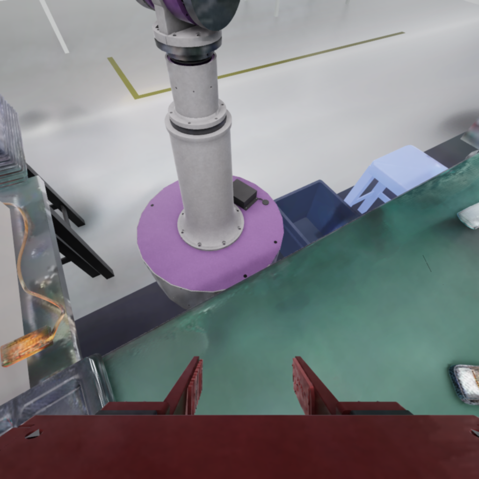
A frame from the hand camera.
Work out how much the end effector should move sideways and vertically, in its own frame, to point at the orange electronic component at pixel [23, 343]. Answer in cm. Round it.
left 34 cm / down 4 cm
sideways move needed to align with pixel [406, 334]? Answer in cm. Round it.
right 21 cm
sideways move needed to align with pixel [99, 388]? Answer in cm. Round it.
left 15 cm
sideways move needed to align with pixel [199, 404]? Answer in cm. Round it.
left 5 cm
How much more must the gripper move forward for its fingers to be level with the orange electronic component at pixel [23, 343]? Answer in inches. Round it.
8 in
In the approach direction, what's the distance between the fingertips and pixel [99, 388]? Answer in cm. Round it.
9 cm
